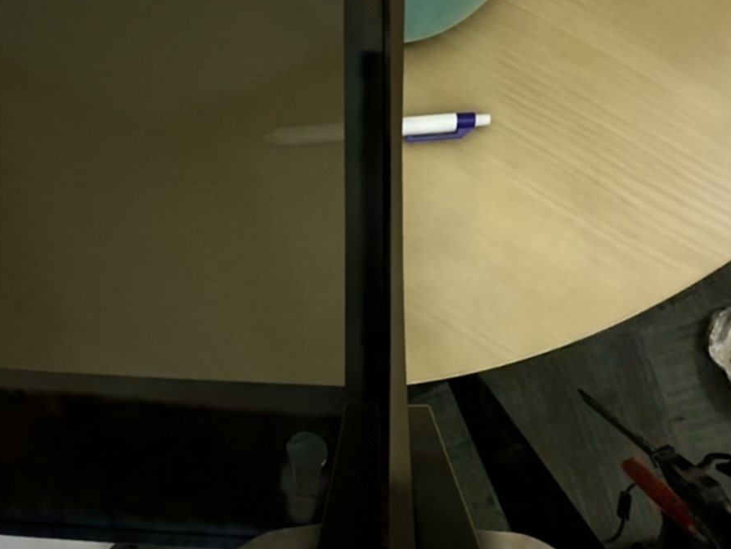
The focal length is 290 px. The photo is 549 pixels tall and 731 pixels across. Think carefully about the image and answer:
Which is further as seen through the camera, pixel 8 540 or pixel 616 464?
pixel 616 464

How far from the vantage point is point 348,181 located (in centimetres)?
7.1

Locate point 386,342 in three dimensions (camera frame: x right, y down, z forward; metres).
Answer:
(0.005, 0.017, 0.072)

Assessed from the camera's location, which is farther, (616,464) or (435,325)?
(616,464)

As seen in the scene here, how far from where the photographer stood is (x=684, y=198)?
170mm

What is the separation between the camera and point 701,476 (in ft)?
0.705

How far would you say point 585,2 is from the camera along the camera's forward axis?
16.7cm

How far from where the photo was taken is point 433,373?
19.3 centimetres

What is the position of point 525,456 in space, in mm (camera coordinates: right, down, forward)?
(240, 270, 431)

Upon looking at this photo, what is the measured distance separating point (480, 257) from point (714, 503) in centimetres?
25.2

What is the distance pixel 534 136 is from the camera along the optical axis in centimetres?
17.5

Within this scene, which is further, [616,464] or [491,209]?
[616,464]

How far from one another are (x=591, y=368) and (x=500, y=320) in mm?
978

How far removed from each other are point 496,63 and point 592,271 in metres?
0.144

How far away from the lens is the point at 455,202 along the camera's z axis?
0.601 ft

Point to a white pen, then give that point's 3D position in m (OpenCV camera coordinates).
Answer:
(433, 124), at (0.042, -0.091, 0.172)

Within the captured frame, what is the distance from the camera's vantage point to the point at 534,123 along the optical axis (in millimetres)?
175
